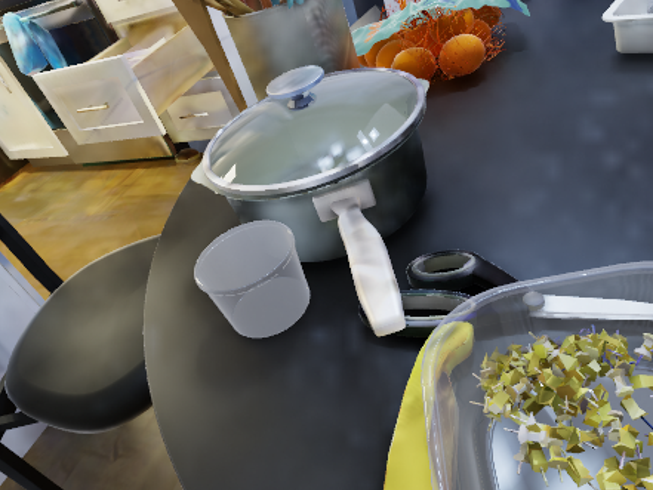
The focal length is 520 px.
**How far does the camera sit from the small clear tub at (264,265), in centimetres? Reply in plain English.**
36.8 centimetres.

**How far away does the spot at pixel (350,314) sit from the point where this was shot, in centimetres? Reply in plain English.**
Approximately 39.0 centimetres.

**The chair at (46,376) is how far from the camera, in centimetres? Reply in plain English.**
Its depth is about 86.9 centimetres.

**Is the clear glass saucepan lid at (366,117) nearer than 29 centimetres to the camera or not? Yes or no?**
No

